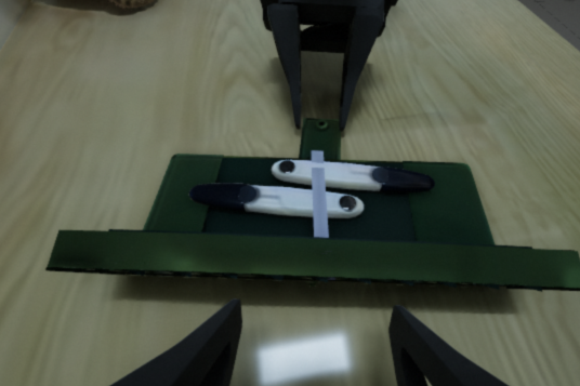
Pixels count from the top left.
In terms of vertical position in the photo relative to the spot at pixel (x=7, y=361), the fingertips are further up.
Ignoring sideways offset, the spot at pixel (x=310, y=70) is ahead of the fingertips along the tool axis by 9 inches.
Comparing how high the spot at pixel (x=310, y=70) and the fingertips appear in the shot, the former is higher.
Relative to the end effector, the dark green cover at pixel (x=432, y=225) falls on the right.
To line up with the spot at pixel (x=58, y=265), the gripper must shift left.
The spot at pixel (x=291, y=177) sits 4 inches from the gripper's fingertips.
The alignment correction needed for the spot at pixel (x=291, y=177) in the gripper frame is 1 inch left and 1 inch up.
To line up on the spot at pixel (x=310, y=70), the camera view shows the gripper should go up.
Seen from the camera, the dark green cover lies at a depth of 7 inches.
